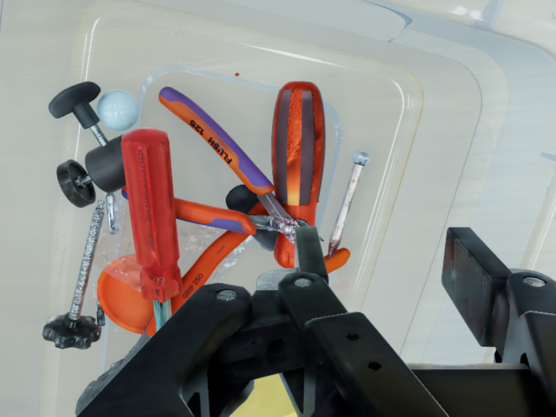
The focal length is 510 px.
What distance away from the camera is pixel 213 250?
1.065 ft

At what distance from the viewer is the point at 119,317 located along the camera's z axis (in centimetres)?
35.8

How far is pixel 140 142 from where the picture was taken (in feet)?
0.89

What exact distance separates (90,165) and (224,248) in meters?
0.10

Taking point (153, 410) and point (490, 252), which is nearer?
point (153, 410)

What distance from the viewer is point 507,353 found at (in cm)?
11.9

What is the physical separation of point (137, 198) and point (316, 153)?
10.4 cm

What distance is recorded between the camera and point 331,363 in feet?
0.30

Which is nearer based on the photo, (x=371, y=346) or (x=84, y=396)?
(x=371, y=346)

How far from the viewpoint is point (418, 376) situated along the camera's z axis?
0.10 metres

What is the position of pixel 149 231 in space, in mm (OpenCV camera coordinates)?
(-74, 13, 294)

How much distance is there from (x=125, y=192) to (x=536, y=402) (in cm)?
27.4

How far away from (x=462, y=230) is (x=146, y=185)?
0.18 m

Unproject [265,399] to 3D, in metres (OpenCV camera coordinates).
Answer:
(-0.008, 0.120, 0.321)

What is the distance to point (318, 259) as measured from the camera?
0.14 m

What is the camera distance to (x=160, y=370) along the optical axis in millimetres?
94

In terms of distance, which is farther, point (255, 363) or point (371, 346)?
point (255, 363)
